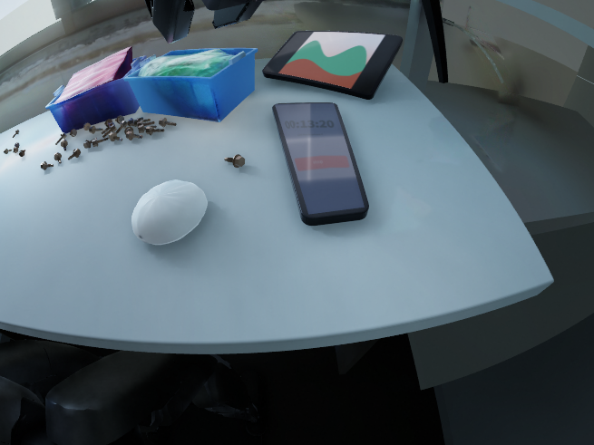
In this picture, how far from the camera is the pink rectangular block located at (114, 67)? Say it as you would aloud.
Twenty-seven centimetres.
Report the depth value at the black touchscreen gadget located at (359, 53). Say it as you would aloud.
Thirty-one centimetres.
Looking at this photo, what's the depth of the blue bin located at (185, 103)? Say it as you would aloud.
Twenty-seven centimetres.
Please tell me the depth of pixel (180, 370) as seen from the camera. Say it as you would aloud.
Thirty-one centimetres.
